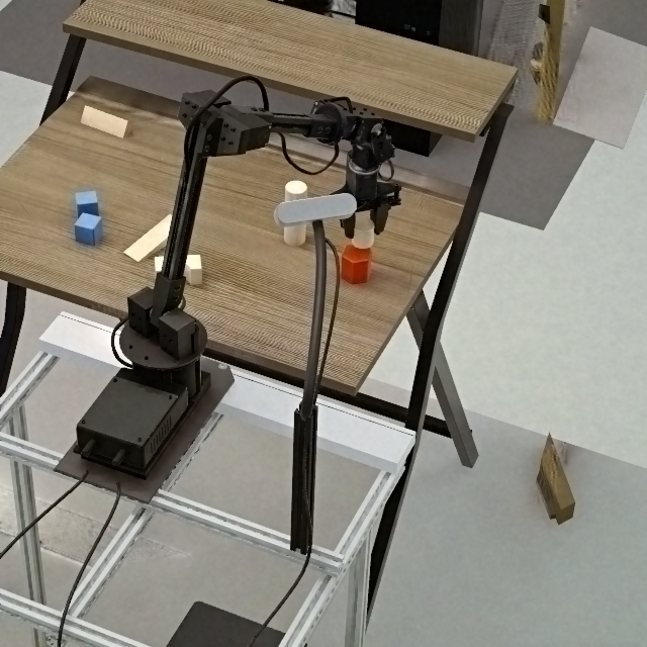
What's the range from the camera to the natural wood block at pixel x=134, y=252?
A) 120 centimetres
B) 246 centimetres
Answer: B
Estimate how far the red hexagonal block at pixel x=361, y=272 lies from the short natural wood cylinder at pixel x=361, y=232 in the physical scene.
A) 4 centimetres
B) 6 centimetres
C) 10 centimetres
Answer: B
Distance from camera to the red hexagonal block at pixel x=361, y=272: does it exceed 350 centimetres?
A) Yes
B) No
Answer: B
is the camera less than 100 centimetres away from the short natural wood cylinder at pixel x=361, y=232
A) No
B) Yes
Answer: A
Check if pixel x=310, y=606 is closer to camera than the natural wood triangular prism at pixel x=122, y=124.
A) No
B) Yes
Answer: B
